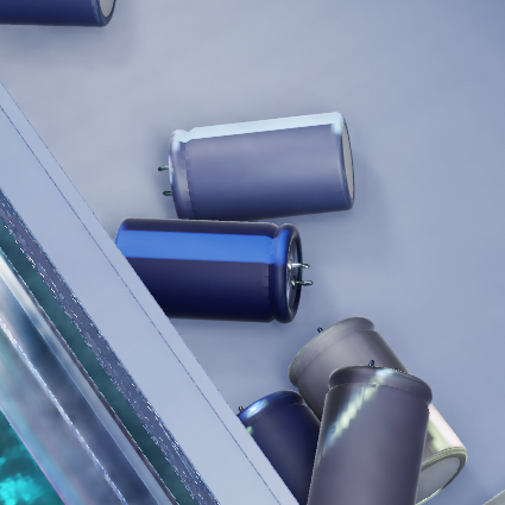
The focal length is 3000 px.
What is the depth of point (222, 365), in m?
1.07
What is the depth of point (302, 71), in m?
1.11
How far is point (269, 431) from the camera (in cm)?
102.1
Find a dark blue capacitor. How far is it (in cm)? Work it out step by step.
Pixel: (215, 266)
Opposite edges: (211, 320), (215, 221)
Size in the image = √((215 - 211)² + (320 - 221)²) = 99 px
Physical size ≈ 3.5 cm
Distance from the camera = focal length · physical size / size in the image = 3000 · 3.5 / 99 = 106.1 cm
